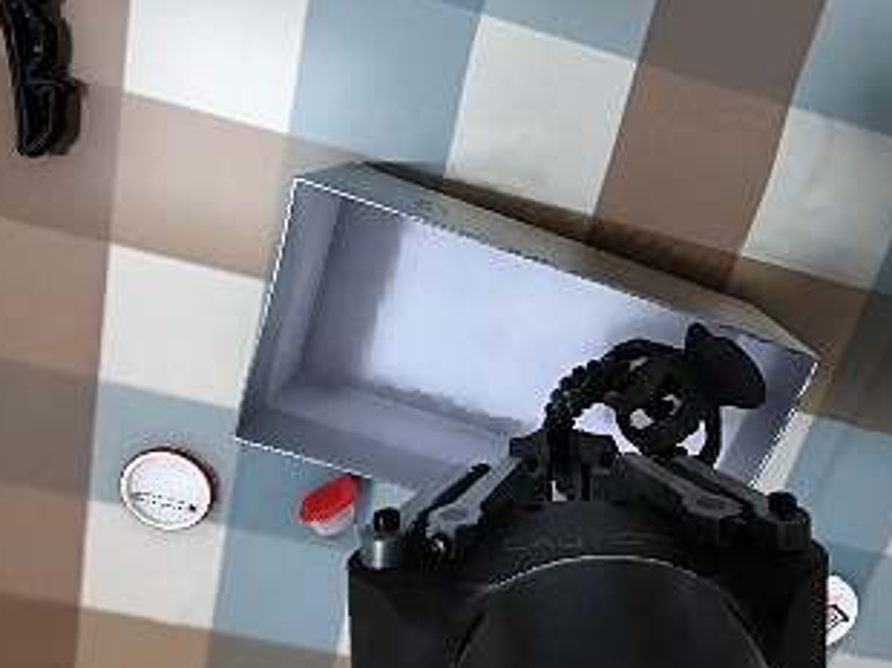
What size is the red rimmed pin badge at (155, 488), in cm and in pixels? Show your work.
Real size: about 4.4 cm
Opposite edges: (120, 488), (215, 488)
Size in the image = 215 - 120 = 95 px
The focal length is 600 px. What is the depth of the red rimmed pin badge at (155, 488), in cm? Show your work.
Depth = focal length * real size / size in the image = 600 * 4.4 / 95 = 27.8 cm
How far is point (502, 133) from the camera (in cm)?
24.7
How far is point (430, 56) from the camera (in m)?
0.24
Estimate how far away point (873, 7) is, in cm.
23.7
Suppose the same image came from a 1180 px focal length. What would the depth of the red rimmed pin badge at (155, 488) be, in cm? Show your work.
Depth = focal length * real size / size in the image = 1180 * 4.4 / 95 = 54.7 cm
